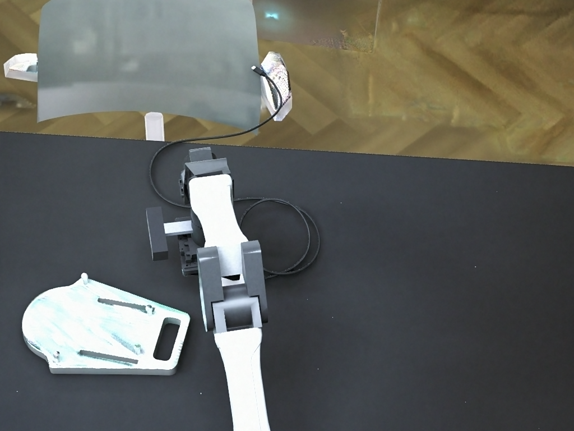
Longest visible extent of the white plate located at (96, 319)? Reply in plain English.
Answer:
The object referred to as the white plate located at (96, 319) is roughly 0.29 metres long.
